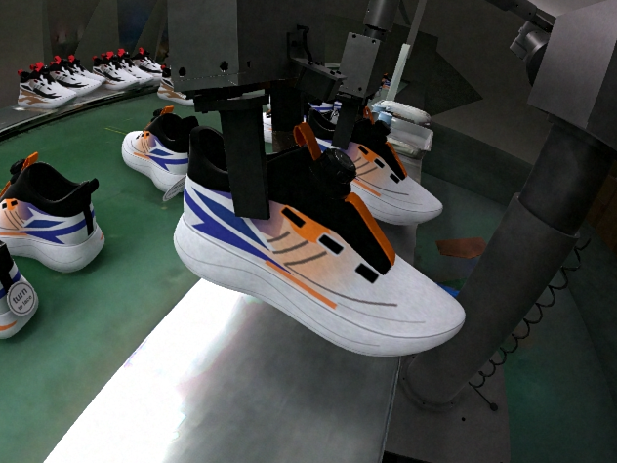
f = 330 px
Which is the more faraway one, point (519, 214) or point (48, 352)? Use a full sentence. Between point (519, 214) and point (48, 352), the object deeper in the scene is point (519, 214).
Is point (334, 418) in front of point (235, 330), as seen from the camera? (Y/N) Y.
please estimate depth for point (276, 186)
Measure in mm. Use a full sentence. The camera is separated from point (276, 186) by 216 millimetres.
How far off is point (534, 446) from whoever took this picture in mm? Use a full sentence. The estimated depth of point (534, 446) from the camera is 895 millimetres.
